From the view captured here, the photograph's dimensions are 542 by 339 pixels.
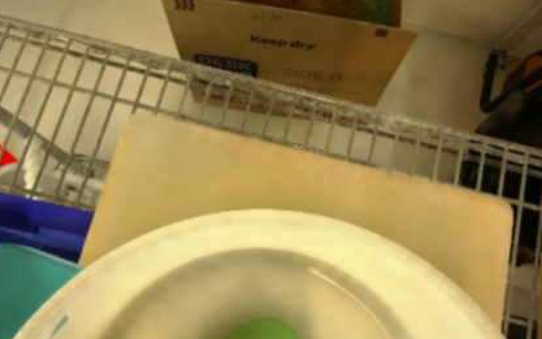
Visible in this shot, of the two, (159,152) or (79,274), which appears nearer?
(79,274)

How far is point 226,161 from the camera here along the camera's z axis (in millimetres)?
164

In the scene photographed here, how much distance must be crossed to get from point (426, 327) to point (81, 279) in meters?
0.094

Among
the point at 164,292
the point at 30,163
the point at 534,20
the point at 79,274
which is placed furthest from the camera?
the point at 534,20

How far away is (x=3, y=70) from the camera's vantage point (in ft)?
1.337

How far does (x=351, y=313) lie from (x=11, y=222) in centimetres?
19.2

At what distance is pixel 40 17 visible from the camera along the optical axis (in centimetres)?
121.6

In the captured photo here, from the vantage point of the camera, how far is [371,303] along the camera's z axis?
0.492 ft

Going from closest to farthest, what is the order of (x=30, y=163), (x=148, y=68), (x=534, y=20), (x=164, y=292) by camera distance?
(x=164, y=292)
(x=148, y=68)
(x=30, y=163)
(x=534, y=20)

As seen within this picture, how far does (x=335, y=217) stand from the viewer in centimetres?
16.1

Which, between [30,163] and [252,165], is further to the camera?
[30,163]

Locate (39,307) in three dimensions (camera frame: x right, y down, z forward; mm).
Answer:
(-50, 30, 94)

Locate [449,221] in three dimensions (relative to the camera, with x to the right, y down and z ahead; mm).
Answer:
(65, 19, 163)

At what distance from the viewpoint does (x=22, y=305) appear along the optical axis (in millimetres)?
94

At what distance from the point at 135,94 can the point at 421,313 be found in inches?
45.23

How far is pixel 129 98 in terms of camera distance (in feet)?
3.829

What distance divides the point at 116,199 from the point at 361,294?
0.093 metres

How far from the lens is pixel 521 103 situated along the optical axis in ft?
2.638

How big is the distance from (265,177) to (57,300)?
8.8cm

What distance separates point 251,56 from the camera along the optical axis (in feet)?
3.007

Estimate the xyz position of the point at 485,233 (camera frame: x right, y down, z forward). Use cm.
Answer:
(7.8, 2.3, 16.2)

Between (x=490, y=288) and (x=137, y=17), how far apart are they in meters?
1.252

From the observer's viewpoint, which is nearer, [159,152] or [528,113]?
[159,152]
